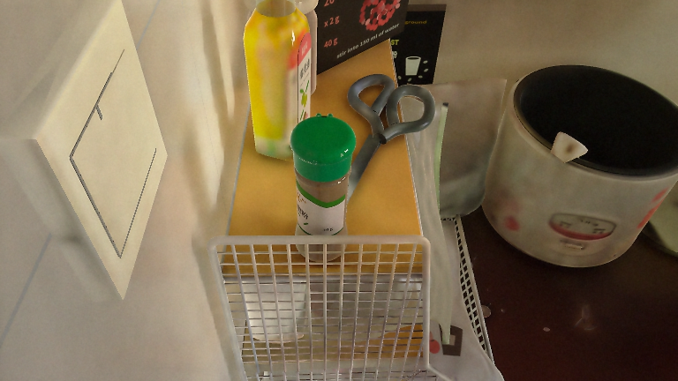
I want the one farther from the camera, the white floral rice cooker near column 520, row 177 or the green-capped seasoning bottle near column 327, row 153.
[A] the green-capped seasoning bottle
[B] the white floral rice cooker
[B] the white floral rice cooker
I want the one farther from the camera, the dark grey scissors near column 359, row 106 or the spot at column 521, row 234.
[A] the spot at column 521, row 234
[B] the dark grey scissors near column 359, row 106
[A] the spot at column 521, row 234
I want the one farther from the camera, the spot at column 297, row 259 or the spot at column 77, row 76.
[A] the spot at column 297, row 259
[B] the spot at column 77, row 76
[A] the spot at column 297, row 259
